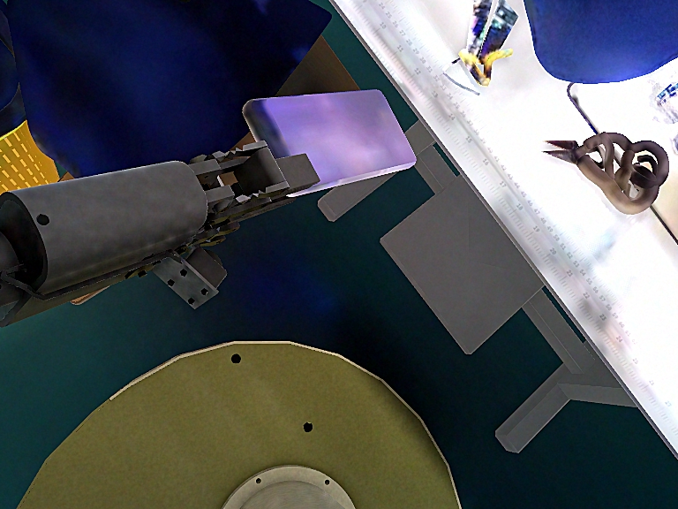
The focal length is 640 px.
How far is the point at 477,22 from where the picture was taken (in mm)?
577

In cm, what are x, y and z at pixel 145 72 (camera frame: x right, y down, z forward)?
(-19.8, -18.6, 65.0)

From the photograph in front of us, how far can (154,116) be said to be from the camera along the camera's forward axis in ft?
2.184

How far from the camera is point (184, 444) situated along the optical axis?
789 millimetres

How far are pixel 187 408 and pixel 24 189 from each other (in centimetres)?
56.2

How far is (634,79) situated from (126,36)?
0.507 meters

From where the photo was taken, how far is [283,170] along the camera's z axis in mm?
426

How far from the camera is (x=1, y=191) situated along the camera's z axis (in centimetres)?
84.0

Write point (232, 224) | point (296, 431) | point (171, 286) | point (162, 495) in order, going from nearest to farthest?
point (171, 286) < point (232, 224) < point (162, 495) < point (296, 431)

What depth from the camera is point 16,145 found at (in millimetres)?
732

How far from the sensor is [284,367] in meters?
0.836

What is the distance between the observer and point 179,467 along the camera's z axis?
30.88 inches

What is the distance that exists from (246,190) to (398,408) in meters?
0.547

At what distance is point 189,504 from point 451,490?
350 millimetres

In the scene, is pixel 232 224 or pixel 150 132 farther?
pixel 150 132

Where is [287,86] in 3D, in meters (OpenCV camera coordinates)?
(-0.060, -0.195, 0.737)

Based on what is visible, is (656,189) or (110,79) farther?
(110,79)

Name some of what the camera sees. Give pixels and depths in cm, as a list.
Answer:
- small yellow handled snips (506, 23): 58.3 cm
- brown scissors (614, 187): 57.6 cm
